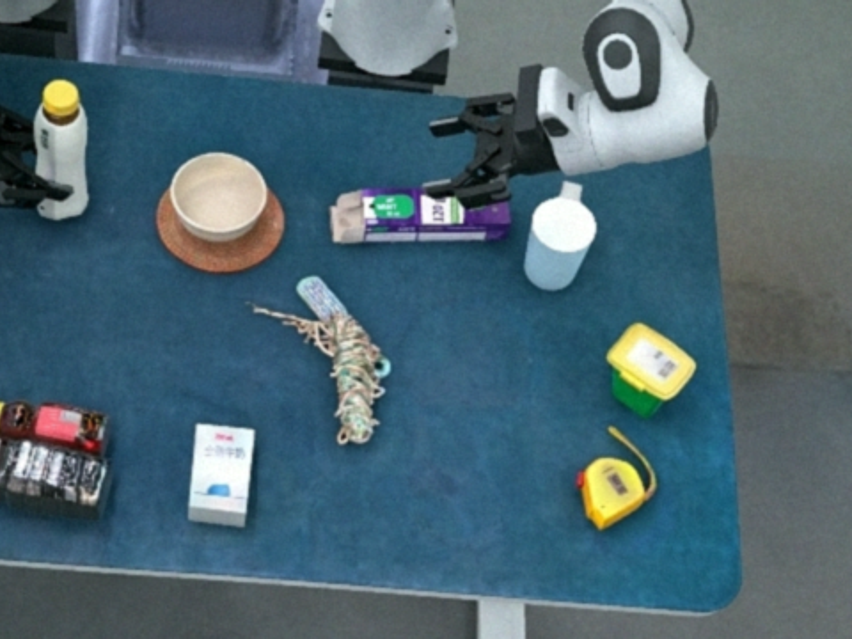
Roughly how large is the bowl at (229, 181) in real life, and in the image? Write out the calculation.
Actual size ≈ 11.6 cm
Edge pixels: (170, 197), (265, 197)
Size in pixels = 265 - 170 = 95 px
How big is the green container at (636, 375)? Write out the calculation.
Actual size ≈ 9.9 cm
Edge pixels: (619, 400), (669, 340)
Size in pixels = sqrt((669 - 619)^2 + (400 - 340)^2) = 78 px
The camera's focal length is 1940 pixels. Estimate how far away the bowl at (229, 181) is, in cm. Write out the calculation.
Distance from the camera = focal length * actual size / size in pixels = 1940 * 11.6 / 95 = 236.9 cm
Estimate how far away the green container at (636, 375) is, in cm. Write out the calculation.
Distance from the camera = focal length * actual size / size in pixels = 1940 * 9.9 / 78 = 246.2 cm
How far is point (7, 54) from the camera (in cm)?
251.5
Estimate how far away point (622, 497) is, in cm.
225.5
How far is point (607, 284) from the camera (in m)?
2.45
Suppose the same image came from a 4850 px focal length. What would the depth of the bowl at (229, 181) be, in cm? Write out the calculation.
Distance from the camera = focal length * actual size / size in pixels = 4850 * 11.6 / 95 = 592.2 cm
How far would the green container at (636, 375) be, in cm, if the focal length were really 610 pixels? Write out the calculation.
Distance from the camera = focal length * actual size / size in pixels = 610 * 9.9 / 78 = 77.4 cm
